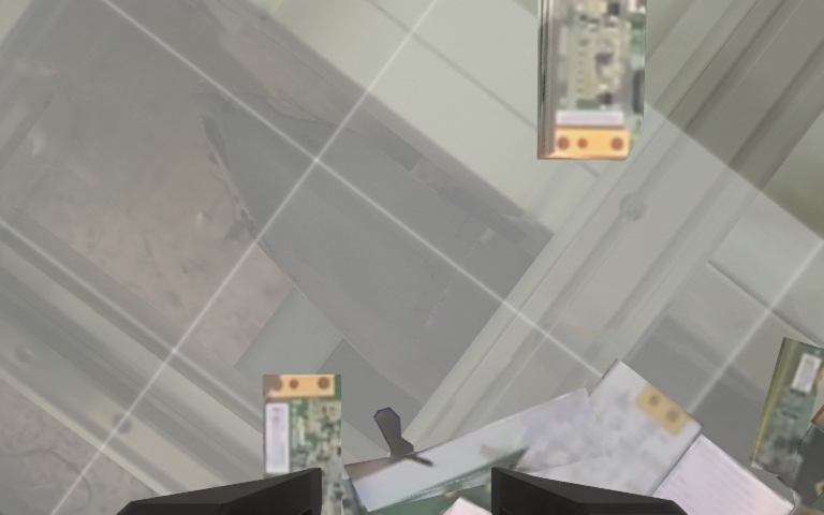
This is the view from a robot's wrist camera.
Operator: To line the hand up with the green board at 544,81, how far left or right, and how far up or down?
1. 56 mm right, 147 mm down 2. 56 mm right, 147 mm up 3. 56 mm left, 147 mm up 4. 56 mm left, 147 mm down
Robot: 2. 56 mm right, 147 mm up
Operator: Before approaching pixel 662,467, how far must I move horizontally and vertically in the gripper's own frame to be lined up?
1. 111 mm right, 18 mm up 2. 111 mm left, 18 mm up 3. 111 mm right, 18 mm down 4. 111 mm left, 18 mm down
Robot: 3. 111 mm right, 18 mm down
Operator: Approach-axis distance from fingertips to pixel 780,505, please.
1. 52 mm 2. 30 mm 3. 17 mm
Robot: 1. 52 mm
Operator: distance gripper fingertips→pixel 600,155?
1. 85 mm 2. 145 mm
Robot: 2. 145 mm
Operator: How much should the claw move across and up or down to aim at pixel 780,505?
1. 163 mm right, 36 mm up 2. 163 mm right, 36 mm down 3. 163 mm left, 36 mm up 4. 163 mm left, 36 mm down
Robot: 2. 163 mm right, 36 mm down
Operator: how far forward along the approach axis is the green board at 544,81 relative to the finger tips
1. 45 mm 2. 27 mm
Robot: 1. 45 mm
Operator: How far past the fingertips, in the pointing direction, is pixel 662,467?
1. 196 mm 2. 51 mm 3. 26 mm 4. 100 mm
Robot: 2. 51 mm
